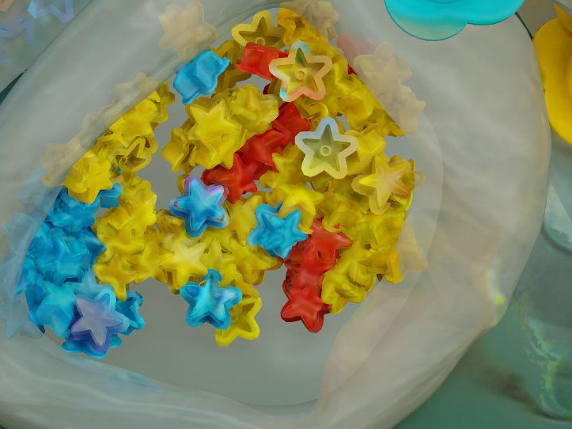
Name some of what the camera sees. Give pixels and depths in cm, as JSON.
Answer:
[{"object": "yellow star", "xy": [323, 140], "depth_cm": 104.3}, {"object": "pale purple star", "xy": [91, 317], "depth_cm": 102.2}]

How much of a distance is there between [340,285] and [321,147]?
0.061 meters

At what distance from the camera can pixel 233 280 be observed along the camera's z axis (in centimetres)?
105.8

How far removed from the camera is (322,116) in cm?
104.3

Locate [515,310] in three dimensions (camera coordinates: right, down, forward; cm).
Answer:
(10.3, 4.3, 107.8)

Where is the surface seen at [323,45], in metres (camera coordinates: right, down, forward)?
(0.017, -0.074, 1.048)

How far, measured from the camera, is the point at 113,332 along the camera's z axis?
1032 mm

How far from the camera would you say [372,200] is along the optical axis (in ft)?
3.427

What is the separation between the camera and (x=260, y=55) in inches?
40.82

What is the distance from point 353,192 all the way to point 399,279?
1.77 inches

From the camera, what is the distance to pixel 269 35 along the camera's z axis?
41.92 inches

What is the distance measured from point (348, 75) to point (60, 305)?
0.526 ft

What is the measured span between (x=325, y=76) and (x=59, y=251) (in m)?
0.138

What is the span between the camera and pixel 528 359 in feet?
3.529

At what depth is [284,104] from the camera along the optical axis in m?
1.055
